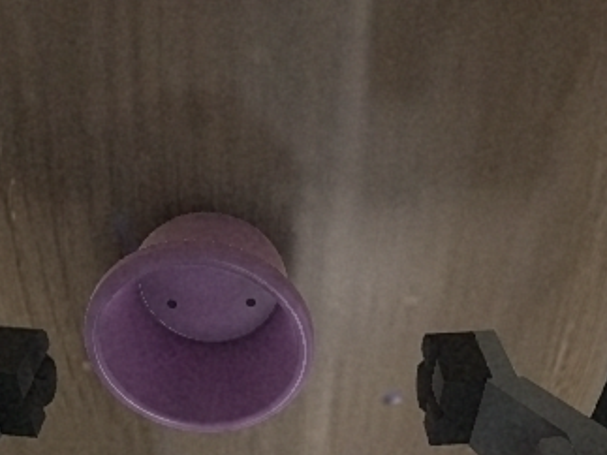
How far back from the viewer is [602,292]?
19.0 centimetres

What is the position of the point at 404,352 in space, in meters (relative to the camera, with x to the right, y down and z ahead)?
(0.034, 0.042, 0.197)

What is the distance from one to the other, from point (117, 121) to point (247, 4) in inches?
1.87

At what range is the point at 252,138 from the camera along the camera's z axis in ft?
0.529

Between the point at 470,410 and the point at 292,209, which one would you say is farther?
the point at 292,209

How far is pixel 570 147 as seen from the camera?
166 mm

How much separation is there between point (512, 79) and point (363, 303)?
81mm

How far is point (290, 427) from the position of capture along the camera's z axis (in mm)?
211

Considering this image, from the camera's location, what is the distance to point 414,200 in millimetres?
172

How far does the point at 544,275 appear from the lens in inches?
7.31

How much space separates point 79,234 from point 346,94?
0.089 m

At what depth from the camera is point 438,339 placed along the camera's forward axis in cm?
11.6

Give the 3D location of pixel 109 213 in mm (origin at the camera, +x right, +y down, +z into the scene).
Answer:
(-57, -4, 170)

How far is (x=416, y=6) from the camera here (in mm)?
146

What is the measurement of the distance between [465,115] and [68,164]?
4.44 inches

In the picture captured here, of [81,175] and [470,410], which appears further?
[81,175]
